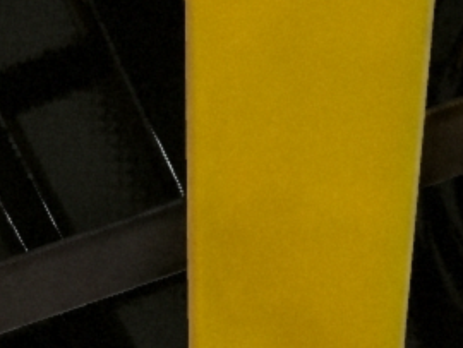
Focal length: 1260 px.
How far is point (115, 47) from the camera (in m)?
0.219
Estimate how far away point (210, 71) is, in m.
0.139
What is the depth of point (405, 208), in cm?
14.8
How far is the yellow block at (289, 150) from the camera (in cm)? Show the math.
Real size ~ 2.7 cm
Opposite edges: (186, 150), (421, 150)
Apparent size = 421 - 186 = 235 px
Depth = focal length * real size / apparent size = 1260 * 2.7 / 235 = 14.5 cm
